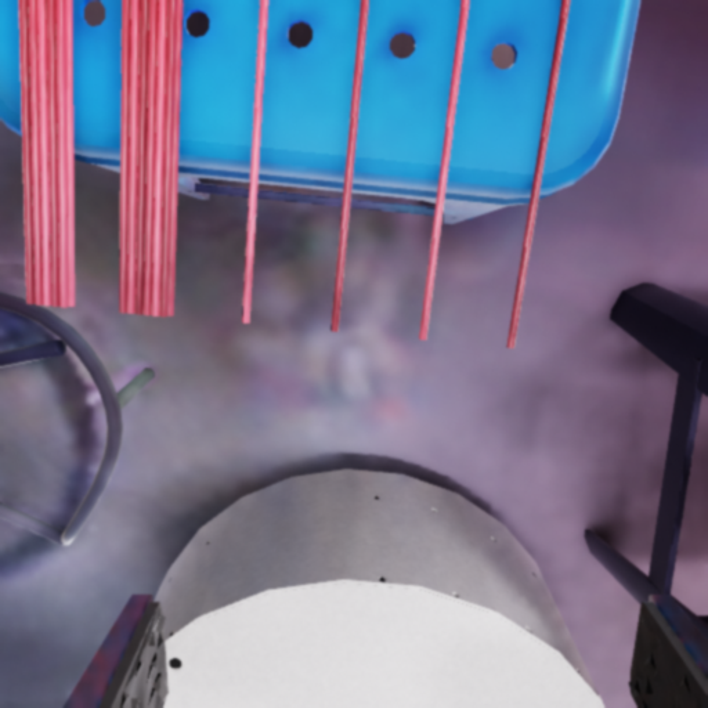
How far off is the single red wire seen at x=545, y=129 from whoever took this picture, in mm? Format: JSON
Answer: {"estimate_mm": 276}
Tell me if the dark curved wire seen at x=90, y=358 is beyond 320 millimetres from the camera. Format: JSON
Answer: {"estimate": true}
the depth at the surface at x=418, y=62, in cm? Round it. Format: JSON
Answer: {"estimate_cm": 27}
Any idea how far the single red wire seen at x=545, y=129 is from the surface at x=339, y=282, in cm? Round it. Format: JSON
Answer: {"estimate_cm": 11}
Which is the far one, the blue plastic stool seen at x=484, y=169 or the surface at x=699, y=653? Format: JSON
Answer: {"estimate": "blue plastic stool seen at x=484, y=169"}
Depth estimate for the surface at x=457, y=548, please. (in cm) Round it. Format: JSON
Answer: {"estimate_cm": 64}
